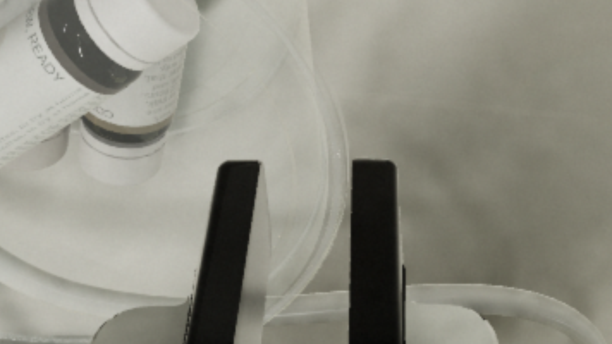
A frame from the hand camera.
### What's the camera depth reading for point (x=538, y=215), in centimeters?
25.9 cm

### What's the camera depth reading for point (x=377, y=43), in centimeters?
21.8 cm

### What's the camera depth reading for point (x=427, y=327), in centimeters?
10.8 cm

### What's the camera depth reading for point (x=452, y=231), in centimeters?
26.5 cm

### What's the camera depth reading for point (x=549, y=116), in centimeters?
23.3 cm

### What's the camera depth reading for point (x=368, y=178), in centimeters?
12.5 cm

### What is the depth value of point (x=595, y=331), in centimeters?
24.6 cm

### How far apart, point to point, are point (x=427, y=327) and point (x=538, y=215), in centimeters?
16.2 cm

